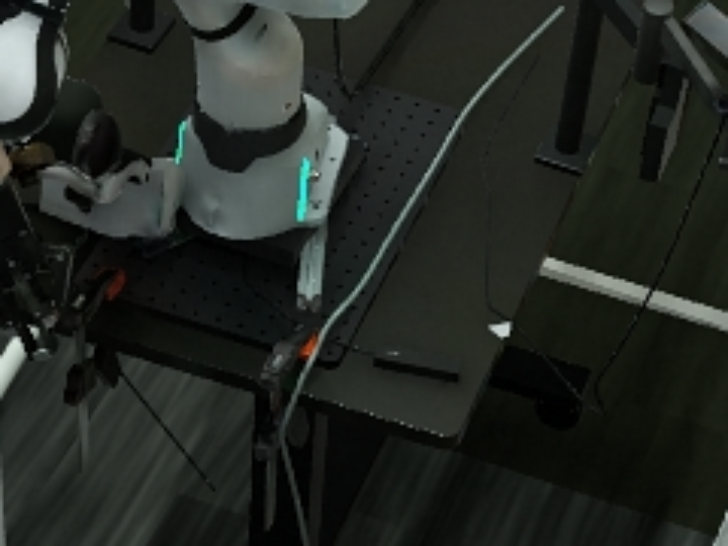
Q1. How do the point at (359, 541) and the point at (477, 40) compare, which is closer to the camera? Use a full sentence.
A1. Weighing the point at (359, 541) against the point at (477, 40) for camera distance, the nearer is the point at (477, 40).

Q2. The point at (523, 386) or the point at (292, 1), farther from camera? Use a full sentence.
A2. For the point at (523, 386) versus the point at (292, 1), the deeper object is the point at (523, 386).

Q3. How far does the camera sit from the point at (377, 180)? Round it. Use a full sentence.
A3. The z-distance from the camera to the point at (377, 180) is 2.9 m.

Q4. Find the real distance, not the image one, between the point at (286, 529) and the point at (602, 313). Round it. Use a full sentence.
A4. The point at (286, 529) and the point at (602, 313) sit about 0.9 m from each other.

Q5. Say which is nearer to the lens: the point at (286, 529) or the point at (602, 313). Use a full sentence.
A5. Comparing how far the point at (286, 529) and the point at (602, 313) are from the camera, the nearer is the point at (286, 529).

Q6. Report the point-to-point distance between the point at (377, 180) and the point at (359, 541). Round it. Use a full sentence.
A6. The point at (359, 541) lies at a distance from the point at (377, 180) of about 0.9 m.

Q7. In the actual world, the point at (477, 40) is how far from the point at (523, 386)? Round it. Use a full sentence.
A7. Measured in 3D, the distance from the point at (477, 40) to the point at (523, 386) is 0.8 m.

